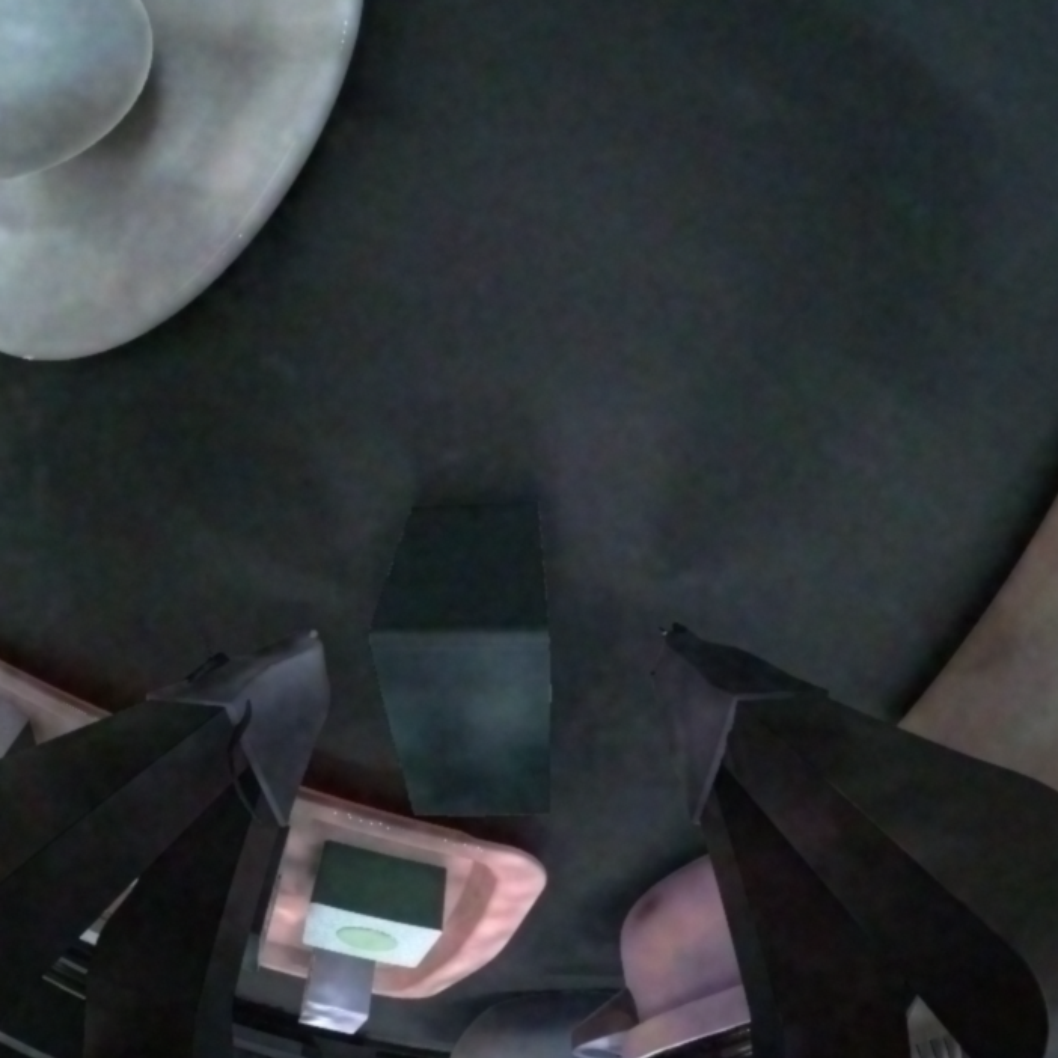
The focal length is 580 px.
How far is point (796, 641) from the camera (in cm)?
11.4
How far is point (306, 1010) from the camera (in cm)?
14.5
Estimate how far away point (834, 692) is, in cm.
12.2
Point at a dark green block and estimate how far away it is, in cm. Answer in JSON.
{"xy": [437, 675], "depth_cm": 6.8}
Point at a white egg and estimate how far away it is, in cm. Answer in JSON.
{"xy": [98, 80], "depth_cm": 3.9}
